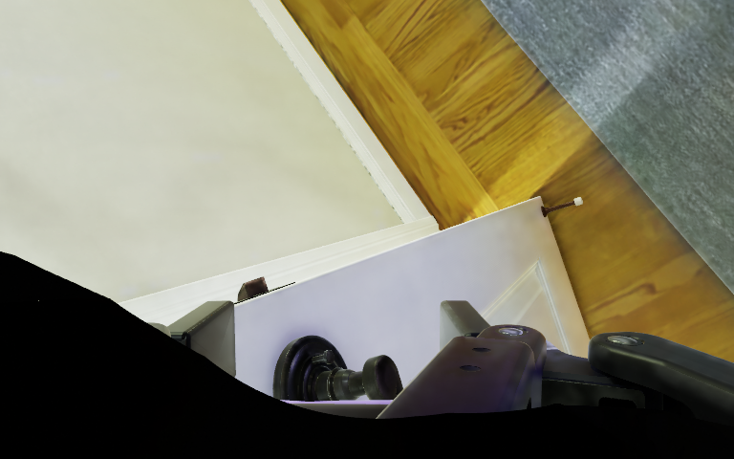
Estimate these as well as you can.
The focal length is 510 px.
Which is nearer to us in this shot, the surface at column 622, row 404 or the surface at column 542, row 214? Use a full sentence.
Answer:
Out of the surface at column 622, row 404 and the surface at column 542, row 214, closest to the camera is the surface at column 622, row 404.
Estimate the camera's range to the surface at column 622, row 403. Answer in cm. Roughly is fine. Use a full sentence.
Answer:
Measured from the camera, the surface at column 622, row 403 is 8 cm away.
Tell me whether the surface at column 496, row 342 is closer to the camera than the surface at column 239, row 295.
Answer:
yes
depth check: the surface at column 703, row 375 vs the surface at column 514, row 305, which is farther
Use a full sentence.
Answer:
Of the surface at column 703, row 375 and the surface at column 514, row 305, the one sitting further away is the surface at column 514, row 305.
